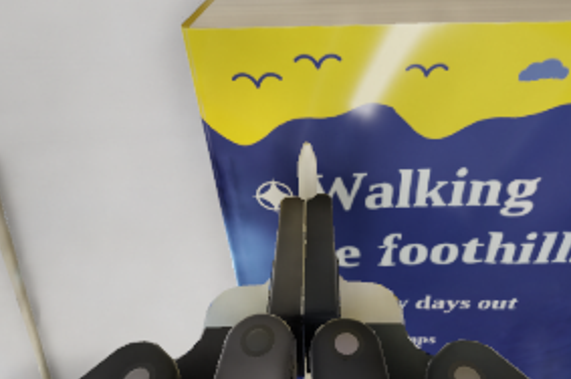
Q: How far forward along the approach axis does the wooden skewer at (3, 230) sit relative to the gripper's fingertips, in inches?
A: Roughly 2.3 in ahead of the tips.
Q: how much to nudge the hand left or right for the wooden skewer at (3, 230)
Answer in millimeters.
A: Just about 145 mm to the left.
